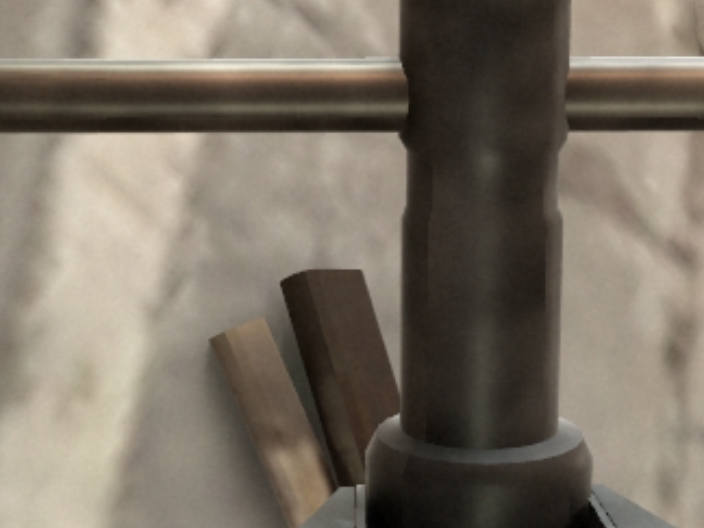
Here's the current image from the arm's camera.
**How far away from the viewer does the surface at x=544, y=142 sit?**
11.7 centimetres.

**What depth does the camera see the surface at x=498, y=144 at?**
11.6 centimetres.

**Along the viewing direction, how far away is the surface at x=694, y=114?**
11.9 centimetres.

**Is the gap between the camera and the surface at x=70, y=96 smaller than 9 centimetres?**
No.

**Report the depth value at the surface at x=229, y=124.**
12.0 centimetres.

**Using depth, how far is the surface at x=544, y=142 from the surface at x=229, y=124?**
2.3 centimetres.

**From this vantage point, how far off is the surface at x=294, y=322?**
30.6 centimetres.

